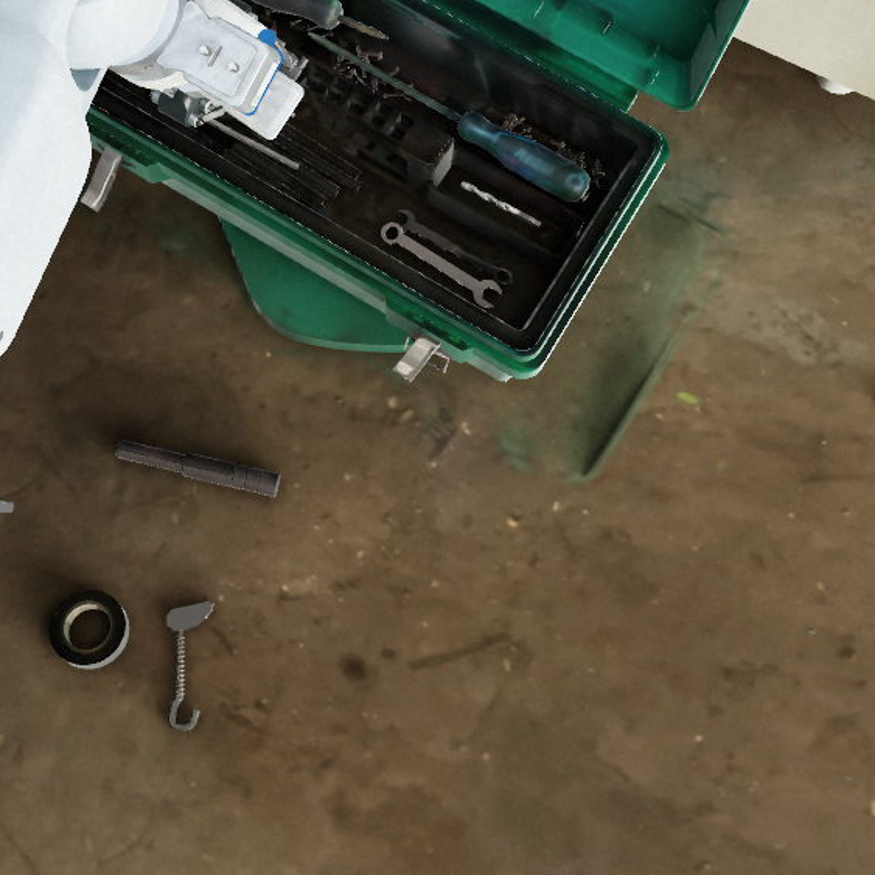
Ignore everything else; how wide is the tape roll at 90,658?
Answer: Around 5.7 cm across.
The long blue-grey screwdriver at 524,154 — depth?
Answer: It's 99.2 cm away.
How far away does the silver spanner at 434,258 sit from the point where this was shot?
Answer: Somewhere near 99.7 cm.
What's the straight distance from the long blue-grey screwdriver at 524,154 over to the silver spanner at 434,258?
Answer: My estimate is 10.8 cm.
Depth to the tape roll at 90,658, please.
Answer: Roughly 96.1 cm.
